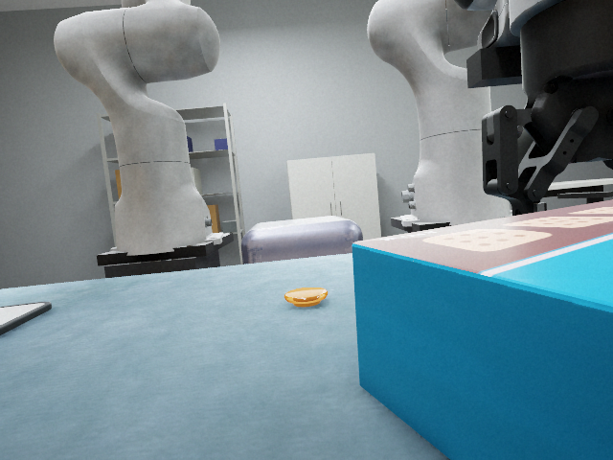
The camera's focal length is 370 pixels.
Distance of the spot at column 488, row 72 from the lens? Answer: 30.6 centimeters.
what depth is the spot at column 120, row 429 at Answer: 12.3 centimeters.
Next, the distance between the orange disc at column 309, row 299 and the whiteboard at column 15, row 313. Answer: 22.6 centimeters.
what depth is the orange disc at column 309, row 299 at Answer: 23.6 centimeters.
How far are the spot at column 440, row 326 and the spot at column 291, row 425 from each other? Answer: 5.9 centimeters.
What's the distance between the spot at column 521, row 201 and the spot at column 364, row 241? Answer: 18.3 centimeters.
